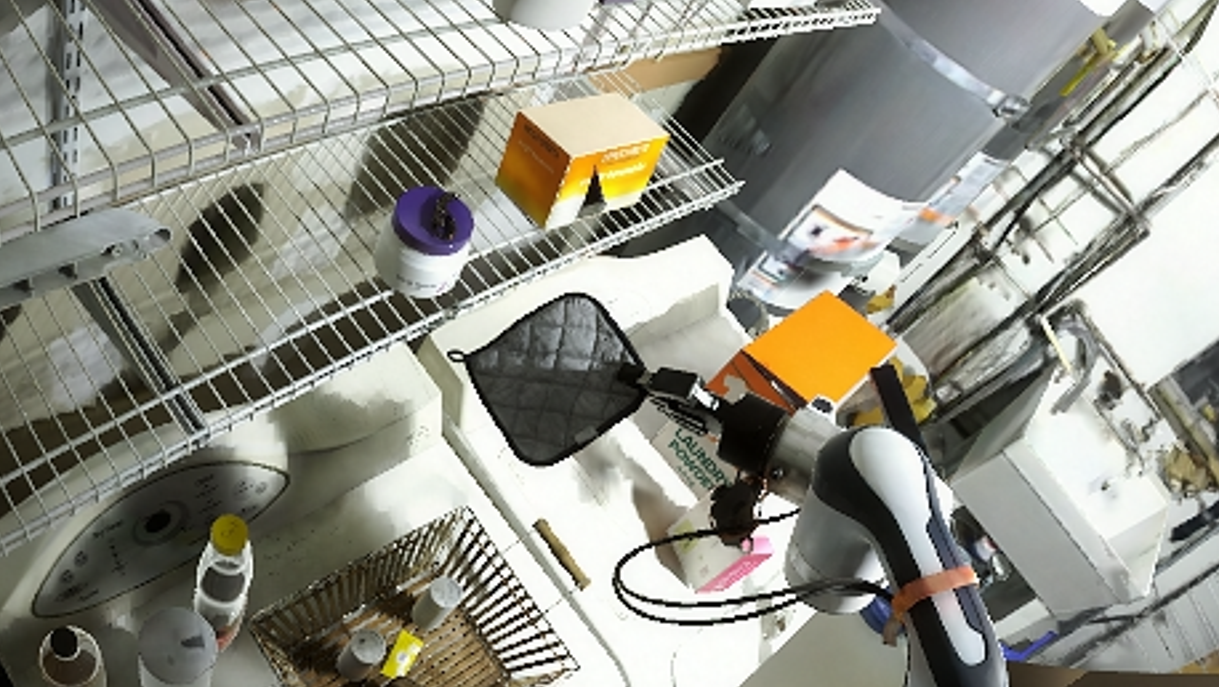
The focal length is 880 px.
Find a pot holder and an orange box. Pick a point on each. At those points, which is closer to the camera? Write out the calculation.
Pot holder: pixel (546, 403), depth ≈ 90.8 cm
Orange box: pixel (552, 182), depth ≈ 104.4 cm
Comparison: 90.8 < 104.4
Closer to the camera: pot holder
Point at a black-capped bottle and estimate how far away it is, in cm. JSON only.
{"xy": [81, 683], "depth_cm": 77.7}
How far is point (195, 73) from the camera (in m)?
0.522
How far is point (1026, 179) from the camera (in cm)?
227.1
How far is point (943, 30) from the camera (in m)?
1.284
